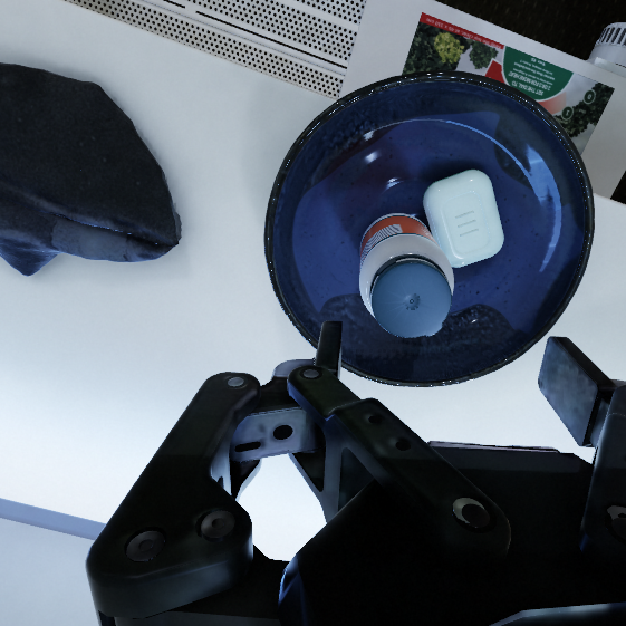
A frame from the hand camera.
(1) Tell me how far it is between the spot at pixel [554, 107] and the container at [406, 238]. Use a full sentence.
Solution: The estimated distance from the container at [406, 238] to the spot at pixel [554, 107] is 12 inches.
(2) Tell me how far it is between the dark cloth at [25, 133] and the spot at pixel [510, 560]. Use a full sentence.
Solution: The estimated distance from the spot at pixel [510, 560] to the dark cloth at [25, 133] is 13 inches.
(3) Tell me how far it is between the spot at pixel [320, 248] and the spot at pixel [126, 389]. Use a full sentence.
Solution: The estimated distance from the spot at pixel [126, 389] to the spot at pixel [320, 248] is 9 inches.
